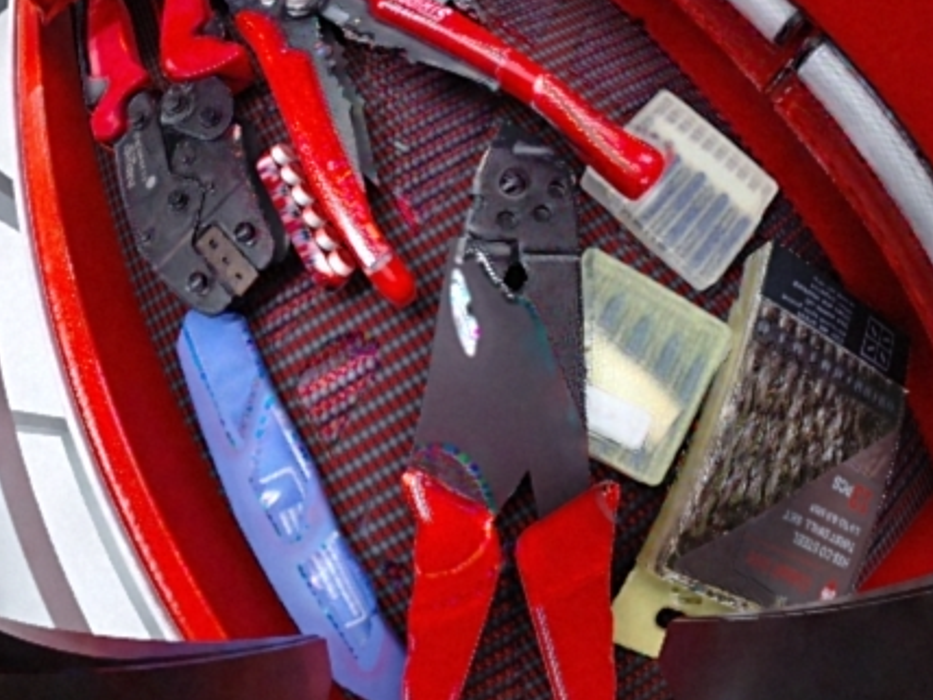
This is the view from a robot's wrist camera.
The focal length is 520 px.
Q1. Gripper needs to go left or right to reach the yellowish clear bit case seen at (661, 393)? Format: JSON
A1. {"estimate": "right"}

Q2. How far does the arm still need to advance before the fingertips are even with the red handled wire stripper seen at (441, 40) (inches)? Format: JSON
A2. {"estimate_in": 3.8}

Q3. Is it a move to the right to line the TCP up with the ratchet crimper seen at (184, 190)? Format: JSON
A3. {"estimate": false}

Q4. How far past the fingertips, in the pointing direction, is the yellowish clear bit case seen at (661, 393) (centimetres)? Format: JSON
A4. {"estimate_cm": 5.7}

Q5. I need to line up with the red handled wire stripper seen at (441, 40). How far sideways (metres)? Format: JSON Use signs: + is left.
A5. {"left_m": 0.010}

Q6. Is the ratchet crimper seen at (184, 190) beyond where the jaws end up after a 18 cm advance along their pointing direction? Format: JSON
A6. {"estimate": false}

